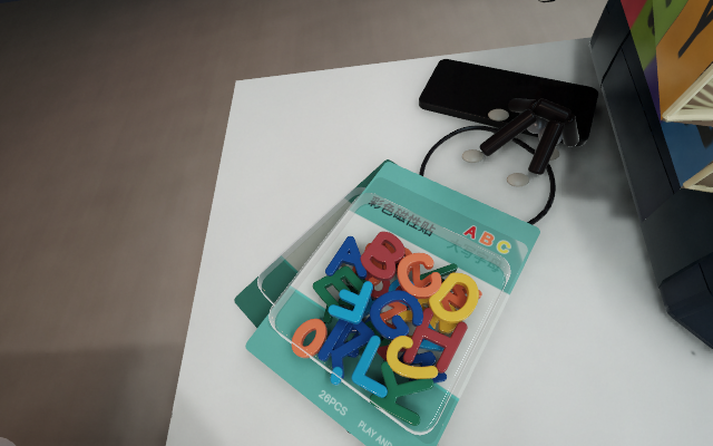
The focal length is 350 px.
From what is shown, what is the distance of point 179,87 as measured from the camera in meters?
1.638

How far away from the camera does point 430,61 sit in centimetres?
40.4

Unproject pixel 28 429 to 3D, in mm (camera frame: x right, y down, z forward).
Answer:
(-895, 564, 952)

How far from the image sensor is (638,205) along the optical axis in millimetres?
274

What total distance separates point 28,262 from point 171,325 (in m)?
0.639

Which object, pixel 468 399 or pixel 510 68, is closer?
pixel 468 399

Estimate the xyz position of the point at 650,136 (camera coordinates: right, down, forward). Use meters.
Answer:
(0.223, -0.066, 0.265)

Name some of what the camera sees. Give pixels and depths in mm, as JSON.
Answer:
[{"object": "pack", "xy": [389, 328], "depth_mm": 216}, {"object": "small tripod", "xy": [550, 118], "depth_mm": 287}]

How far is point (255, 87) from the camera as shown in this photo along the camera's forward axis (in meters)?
0.413

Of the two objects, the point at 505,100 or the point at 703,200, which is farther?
the point at 505,100

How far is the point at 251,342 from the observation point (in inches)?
9.46

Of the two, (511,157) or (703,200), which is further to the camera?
(511,157)

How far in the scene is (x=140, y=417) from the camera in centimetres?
93.8

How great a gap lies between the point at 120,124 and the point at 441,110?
5.507 ft

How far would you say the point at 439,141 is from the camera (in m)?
0.335

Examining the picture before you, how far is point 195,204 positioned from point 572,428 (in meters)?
1.303

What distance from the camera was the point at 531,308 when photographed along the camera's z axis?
255 millimetres

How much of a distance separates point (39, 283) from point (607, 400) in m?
1.564
